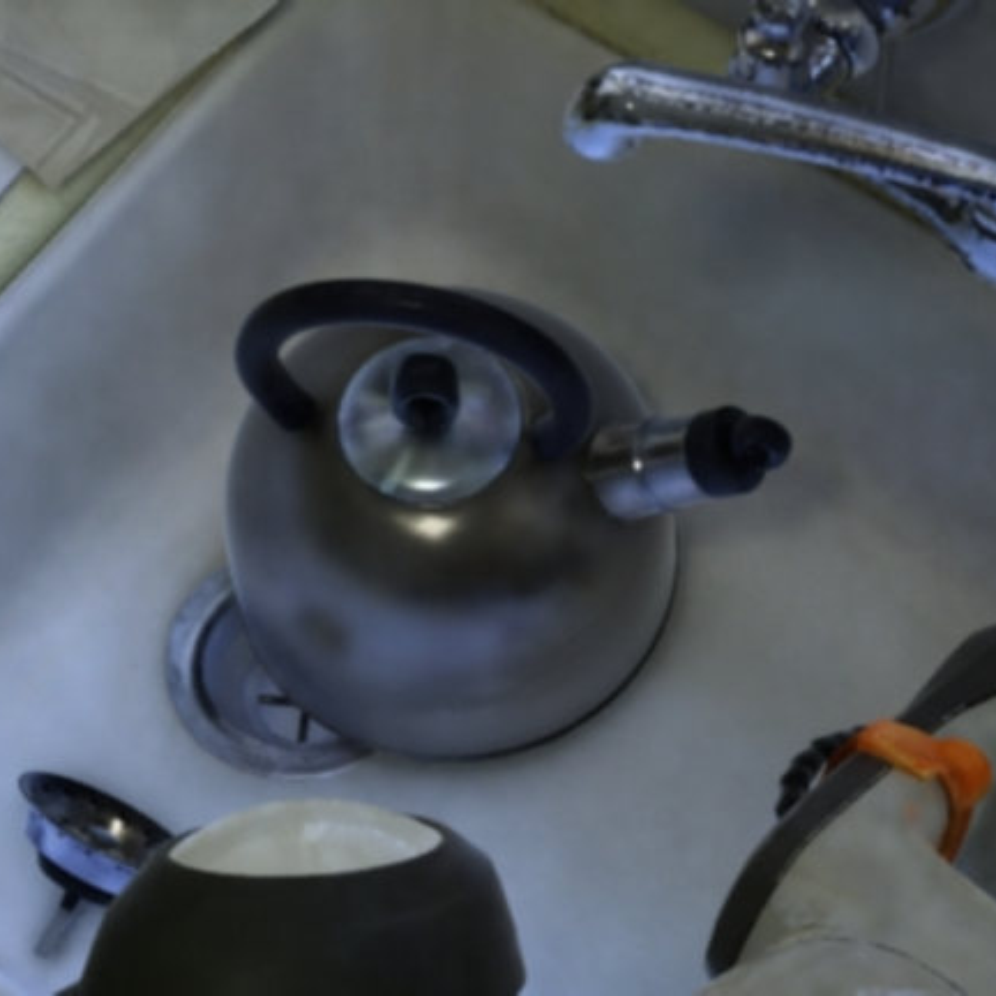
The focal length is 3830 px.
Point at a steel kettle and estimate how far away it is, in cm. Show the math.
Pixel: (487, 635)
Edge pixels: (224, 521), (675, 521)
Size in pixels = 675 - 224 = 451 px
True size ≈ 18.6 cm
Depth = focal length * true size / size in pixels = 3830 * 18.6 / 451 = 158.0 cm
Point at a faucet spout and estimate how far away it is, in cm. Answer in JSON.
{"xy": [706, 111], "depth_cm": 130.8}
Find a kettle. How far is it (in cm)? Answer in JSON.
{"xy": [450, 450], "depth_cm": 152.3}
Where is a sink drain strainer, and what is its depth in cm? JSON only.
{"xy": [93, 842], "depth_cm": 157.2}
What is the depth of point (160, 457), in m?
1.685
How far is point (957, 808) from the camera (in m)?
1.156
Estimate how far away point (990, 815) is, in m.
1.208
